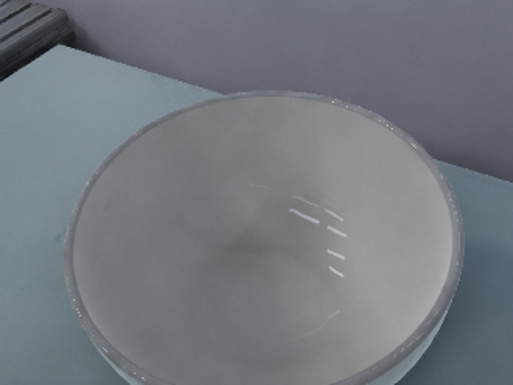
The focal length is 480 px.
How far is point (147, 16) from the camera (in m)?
0.37
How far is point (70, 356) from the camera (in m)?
0.19
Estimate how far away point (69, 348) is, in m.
0.19
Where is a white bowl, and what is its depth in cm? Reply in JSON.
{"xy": [219, 254], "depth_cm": 20.2}
